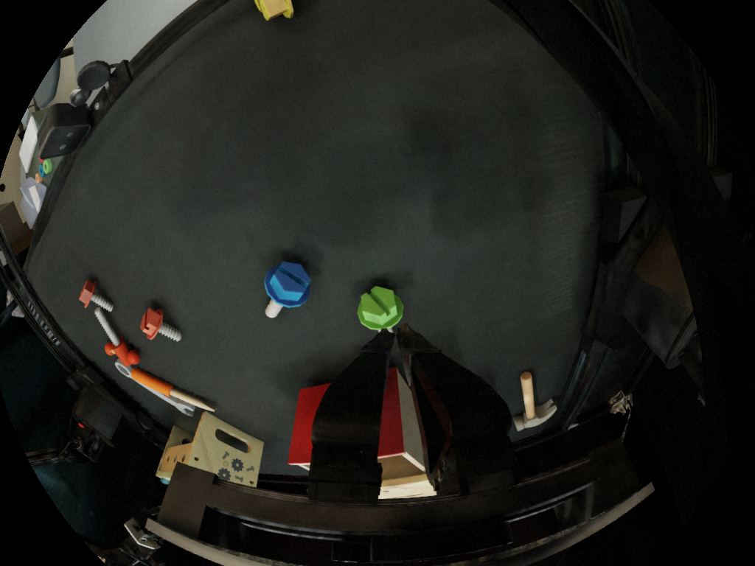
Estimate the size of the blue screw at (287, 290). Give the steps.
Physical span ≈ 3.2 cm
Edges: (286, 261), (288, 307)
Apparent span = √((288 - 286)² + (307 - 261)²) = 46 px
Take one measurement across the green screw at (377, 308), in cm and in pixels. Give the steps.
Physical span ≈ 3.5 cm
Edges: (359, 304), (402, 315)
Apparent span = √((402 - 359)² + (315 - 304)²) = 44 px
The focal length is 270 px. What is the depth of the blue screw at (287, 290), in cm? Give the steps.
Distance = focal length × physical span / apparent span = 270 × 3.2 / 46 = 18.8 cm
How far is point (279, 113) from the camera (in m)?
0.135
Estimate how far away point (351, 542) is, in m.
0.389
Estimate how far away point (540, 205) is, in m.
0.171
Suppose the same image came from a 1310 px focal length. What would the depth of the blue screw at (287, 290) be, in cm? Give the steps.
Distance = focal length × physical span / apparent span = 1310 × 3.2 / 46 = 91.1 cm
